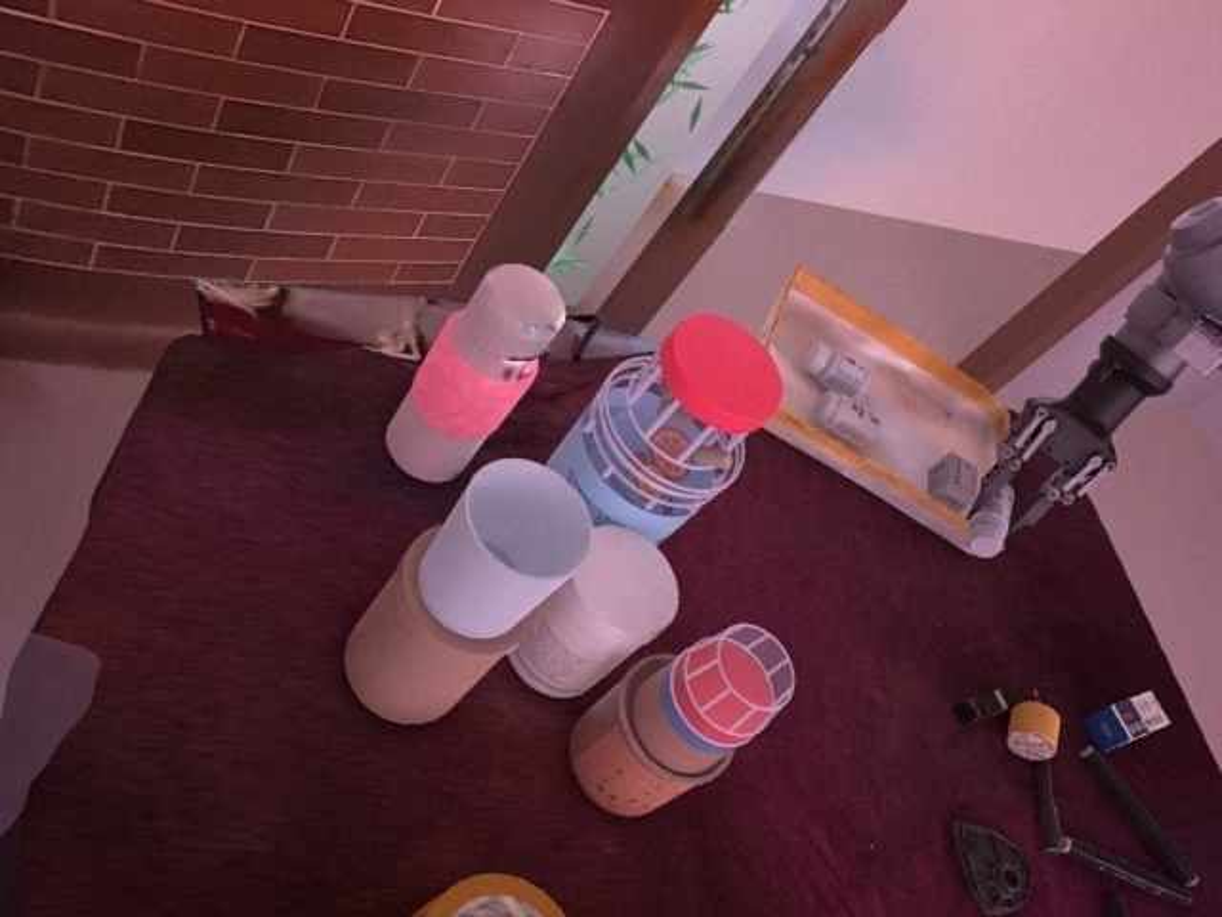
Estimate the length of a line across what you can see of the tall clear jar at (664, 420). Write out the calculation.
Real span: about 10.9 cm
Opposite edges: (618, 366), (723, 489)
Apparent span = sqrt((723 - 618)^2 + (489 - 366)^2) = 162 px
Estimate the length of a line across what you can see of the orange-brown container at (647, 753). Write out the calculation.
Real span: about 7.9 cm
Opposite edges: (610, 691), (673, 796)
Apparent span = sqrt((673 - 610)^2 + (796 - 691)^2) = 122 px
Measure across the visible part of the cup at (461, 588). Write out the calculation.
Real span: about 8.6 cm
Opposite edges: (410, 545), (521, 640)
Apparent span = sqrt((521 - 410)^2 + (640 - 545)^2) = 146 px
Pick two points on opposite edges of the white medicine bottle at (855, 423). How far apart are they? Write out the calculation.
Real span: about 4.9 cm
Opposite edges: (834, 410), (876, 436)
Apparent span = sqrt((876 - 834)^2 + (436 - 410)^2) = 49 px
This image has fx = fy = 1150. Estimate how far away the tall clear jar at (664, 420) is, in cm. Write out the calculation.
Depth = focal length * real span / apparent span = 1150 * 10.9 / 162 = 77.4 cm
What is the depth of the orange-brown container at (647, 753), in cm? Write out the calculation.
Depth = focal length * real span / apparent span = 1150 * 7.9 / 122 = 74.5 cm
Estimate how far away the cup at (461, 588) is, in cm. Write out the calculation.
Depth = focal length * real span / apparent span = 1150 * 8.6 / 146 = 67.7 cm
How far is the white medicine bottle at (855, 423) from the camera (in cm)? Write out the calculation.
Depth = focal length * real span / apparent span = 1150 * 4.9 / 49 = 115.0 cm
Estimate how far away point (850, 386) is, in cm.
114.5
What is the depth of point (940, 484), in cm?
113.2
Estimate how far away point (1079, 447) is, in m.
1.00
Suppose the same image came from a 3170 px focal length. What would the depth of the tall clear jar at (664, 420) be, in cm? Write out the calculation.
Depth = focal length * real span / apparent span = 3170 * 10.9 / 162 = 213.3 cm
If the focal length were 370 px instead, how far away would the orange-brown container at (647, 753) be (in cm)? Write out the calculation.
Depth = focal length * real span / apparent span = 370 * 7.9 / 122 = 24.0 cm
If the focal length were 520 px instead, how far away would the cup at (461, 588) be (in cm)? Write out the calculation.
Depth = focal length * real span / apparent span = 520 * 8.6 / 146 = 30.6 cm
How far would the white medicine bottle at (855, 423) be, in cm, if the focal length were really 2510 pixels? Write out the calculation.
Depth = focal length * real span / apparent span = 2510 * 4.9 / 49 = 251.0 cm
